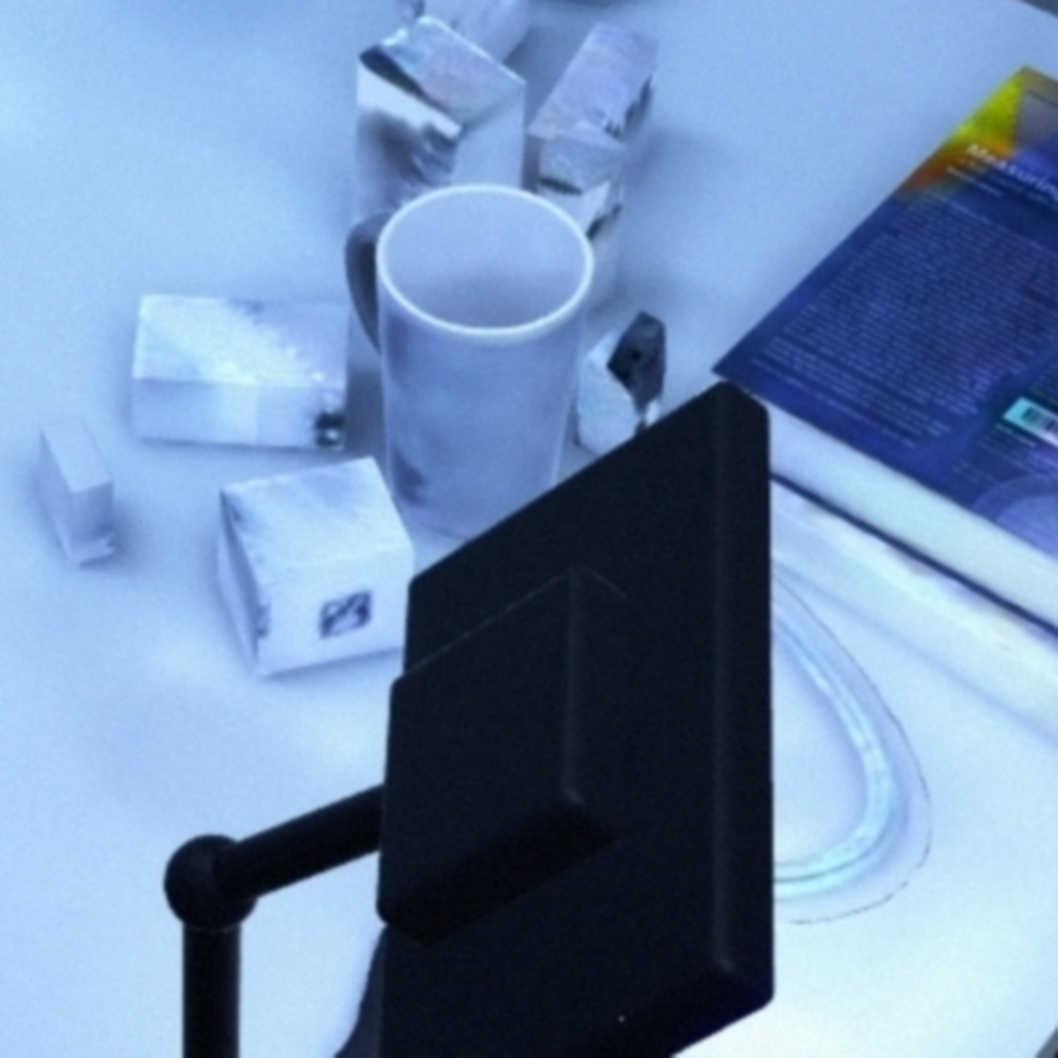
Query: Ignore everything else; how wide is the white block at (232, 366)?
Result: 0.2ft
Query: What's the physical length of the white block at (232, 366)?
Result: 0.3ft
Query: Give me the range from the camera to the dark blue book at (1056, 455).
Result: 6.2ft
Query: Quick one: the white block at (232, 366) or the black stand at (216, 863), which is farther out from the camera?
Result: the white block
